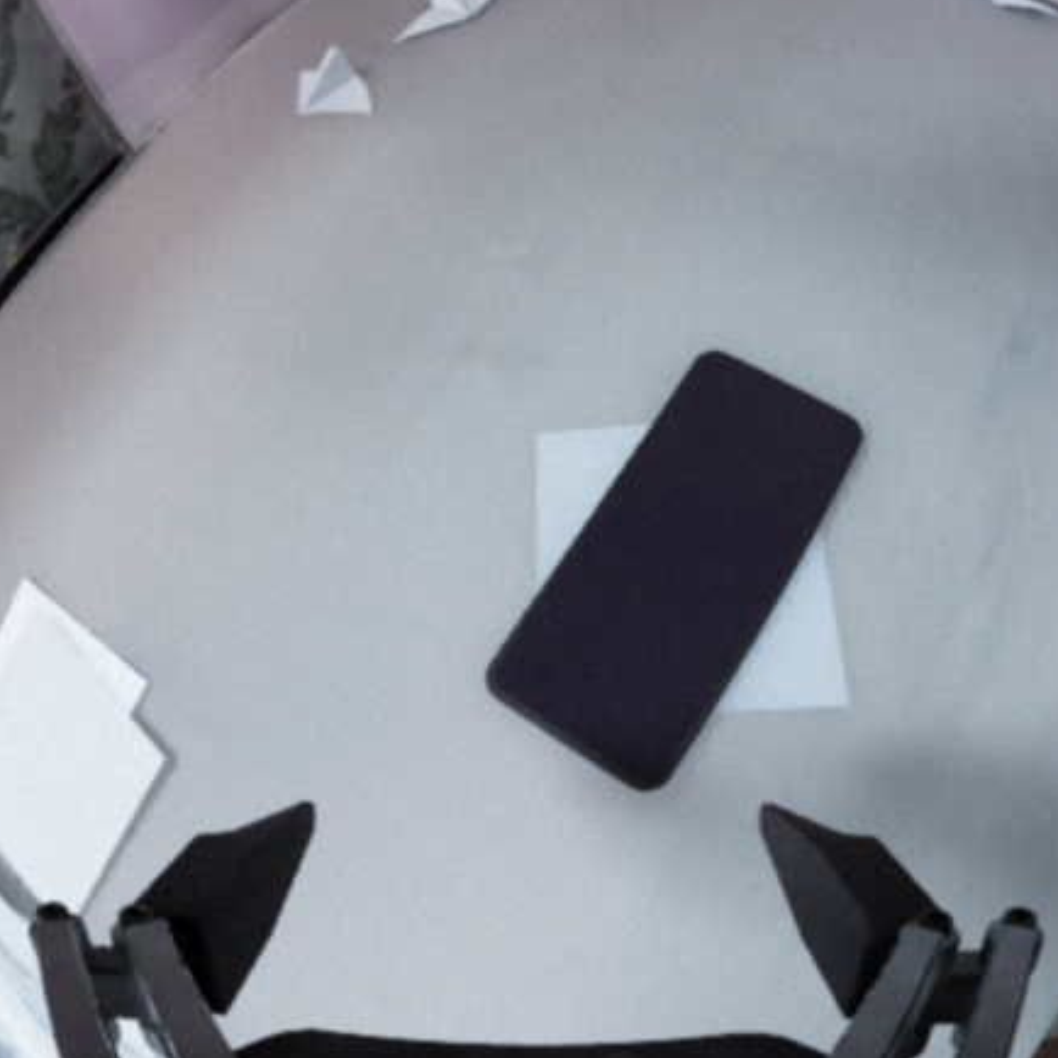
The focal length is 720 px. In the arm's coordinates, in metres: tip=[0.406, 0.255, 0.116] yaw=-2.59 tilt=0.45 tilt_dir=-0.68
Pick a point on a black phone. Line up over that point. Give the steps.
Black phone: pixel (708, 481)
Going straight down, the gripper lands at: (574, 796)
Gap right in the picture ≈ 0.049 m
Gap up in the picture ≈ 0.104 m
Picture right, in the arm's axes = (cos(yaw), sin(yaw)) = (cos(-2.59), sin(-2.59)) = (-0.852, -0.524)
Picture up, in the arm's axes = (-sin(yaw), cos(yaw)) = (0.524, -0.852)
Move = gap right · picture right + gap up · picture up = 0.049 · (-0.852, -0.524) + 0.104 · (0.524, -0.852) = (0.013, -0.114) m
Target = tip + move = (0.406, 0.255) + (0.013, -0.114) = (0.419, 0.141) m
Length of the move = √(0.013² + (-0.114)²) = 0.115 m
Lined up before moving (within 0.02 m)? 0.115 ≥ 0.02, so no
